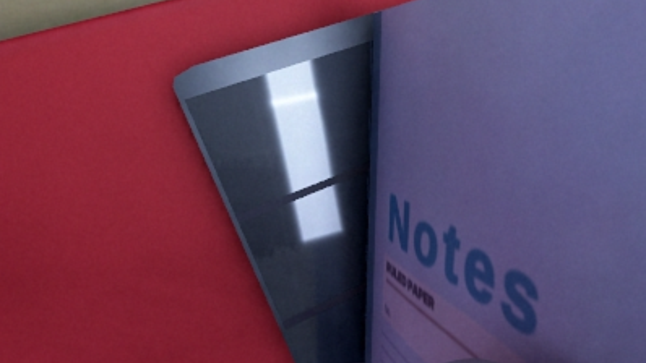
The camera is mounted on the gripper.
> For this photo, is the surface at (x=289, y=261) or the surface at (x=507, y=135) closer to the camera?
The surface at (x=507, y=135).
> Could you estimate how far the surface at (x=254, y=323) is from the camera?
Approx. 7.3 inches.
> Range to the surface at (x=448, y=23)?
Approx. 4.8 inches.
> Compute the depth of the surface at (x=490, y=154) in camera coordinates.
Approx. 4.2 inches.
